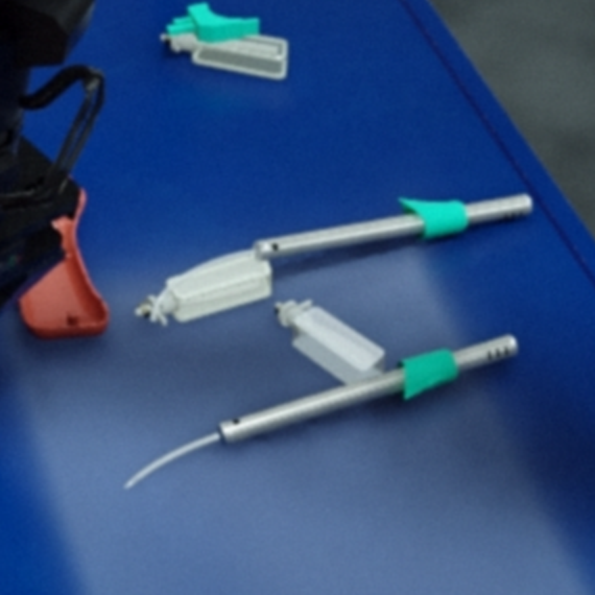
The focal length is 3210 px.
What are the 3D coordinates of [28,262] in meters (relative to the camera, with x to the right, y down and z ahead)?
(-0.102, -0.013, 1.212)

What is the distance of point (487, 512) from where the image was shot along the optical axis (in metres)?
1.222

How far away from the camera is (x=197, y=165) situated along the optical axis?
1.416 metres

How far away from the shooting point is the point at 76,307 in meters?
1.325

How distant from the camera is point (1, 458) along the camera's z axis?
124.7 cm

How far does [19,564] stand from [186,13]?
406 millimetres

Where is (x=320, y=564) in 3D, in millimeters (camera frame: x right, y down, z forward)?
(9, 100, 1197)

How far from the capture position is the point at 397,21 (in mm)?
1518

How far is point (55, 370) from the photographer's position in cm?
129.3

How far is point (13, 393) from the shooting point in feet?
4.202

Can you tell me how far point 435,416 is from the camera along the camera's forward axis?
1.271m

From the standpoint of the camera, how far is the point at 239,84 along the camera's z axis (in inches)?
57.94

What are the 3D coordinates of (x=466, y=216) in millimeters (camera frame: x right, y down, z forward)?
(72, -35, 1366)

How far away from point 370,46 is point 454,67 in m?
0.041
